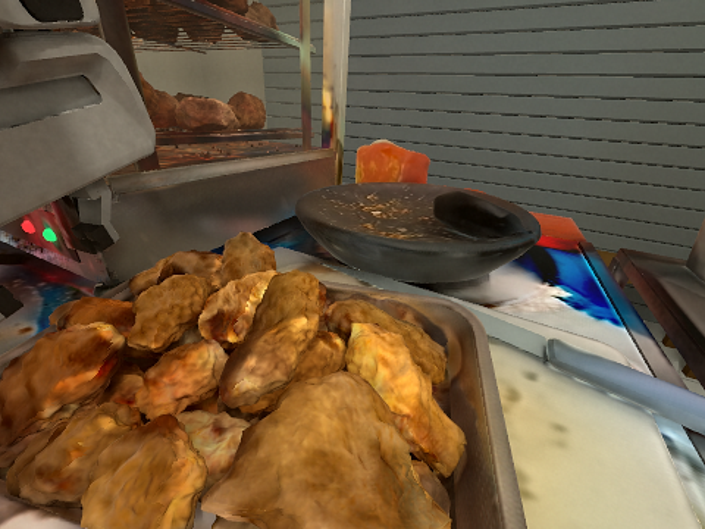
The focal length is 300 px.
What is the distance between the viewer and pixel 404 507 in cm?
11.1

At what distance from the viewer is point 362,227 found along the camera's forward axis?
0.43m

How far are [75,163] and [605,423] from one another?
0.38 metres

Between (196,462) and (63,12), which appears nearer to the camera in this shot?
(196,462)

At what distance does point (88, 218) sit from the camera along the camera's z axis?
8.14 inches

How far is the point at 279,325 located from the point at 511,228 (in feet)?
1.02

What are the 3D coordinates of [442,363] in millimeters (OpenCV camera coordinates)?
(67, 72, 217)

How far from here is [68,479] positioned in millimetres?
124

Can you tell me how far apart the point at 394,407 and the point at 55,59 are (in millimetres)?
250

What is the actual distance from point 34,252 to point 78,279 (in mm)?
50

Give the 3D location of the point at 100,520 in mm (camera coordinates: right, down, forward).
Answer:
(-91, 93, 110)

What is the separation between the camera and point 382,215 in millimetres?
499

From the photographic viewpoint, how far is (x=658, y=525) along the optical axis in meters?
0.15

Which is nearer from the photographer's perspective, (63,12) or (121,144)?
(63,12)

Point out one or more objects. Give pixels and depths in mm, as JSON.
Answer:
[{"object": "fried wing", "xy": [156, 306], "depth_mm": 177}]

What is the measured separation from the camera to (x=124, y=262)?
0.30 m

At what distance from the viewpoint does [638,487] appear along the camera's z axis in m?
0.17

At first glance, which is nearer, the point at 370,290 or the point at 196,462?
the point at 196,462
